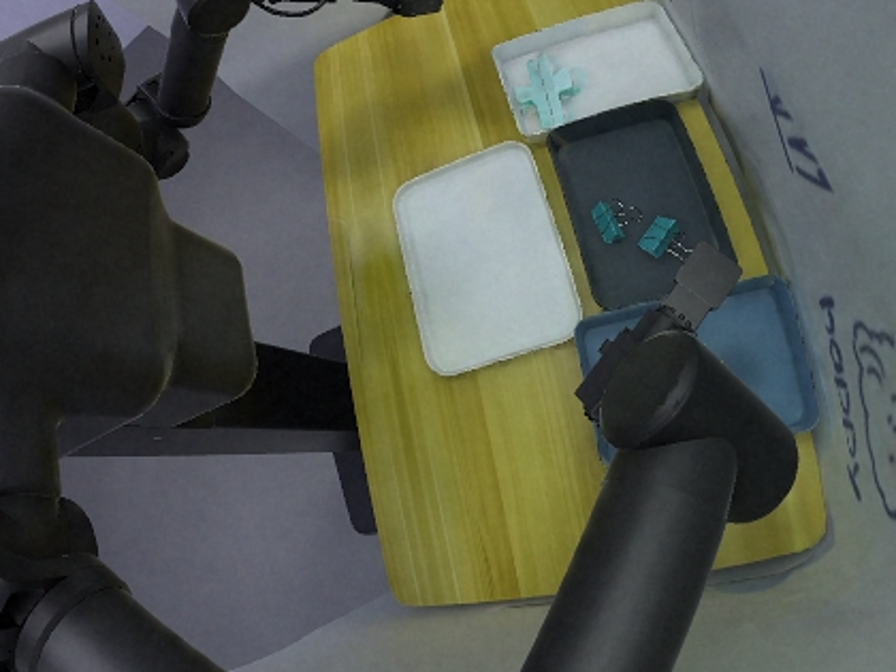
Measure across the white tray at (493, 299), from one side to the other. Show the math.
Physical size ~ 22.1 cm
Opposite edges: (407, 280), (558, 234)
Size in the image = sqrt((558 - 407)**2 + (280 - 234)**2) = 158 px
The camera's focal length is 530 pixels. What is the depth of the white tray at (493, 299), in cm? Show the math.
Depth = focal length * physical size / size in the image = 530 * 22.1 / 158 = 74.1 cm
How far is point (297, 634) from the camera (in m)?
1.661
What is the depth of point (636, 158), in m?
0.638
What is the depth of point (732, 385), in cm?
26.3
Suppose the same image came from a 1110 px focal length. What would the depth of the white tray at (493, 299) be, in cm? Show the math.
Depth = focal length * physical size / size in the image = 1110 * 22.1 / 158 = 155.3 cm
